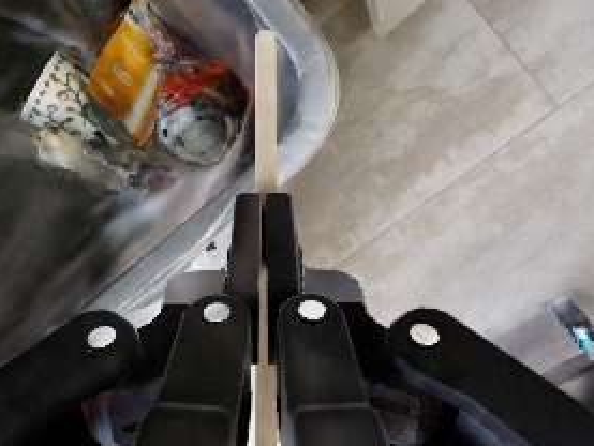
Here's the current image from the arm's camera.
**Q: distance between the orange snack bag near (114, 84) and the surface at (547, 106)?**
631 mm

**Estimate the camera's range to the surface at (419, 43).**
765 mm

**Please determine how far apart the surface at (209, 301) and the surface at (419, 43) are.**
766 mm

**Estimate, in the real 3D scene, the distance from the surface at (91, 48) to the surface at (26, 318).**
266 mm

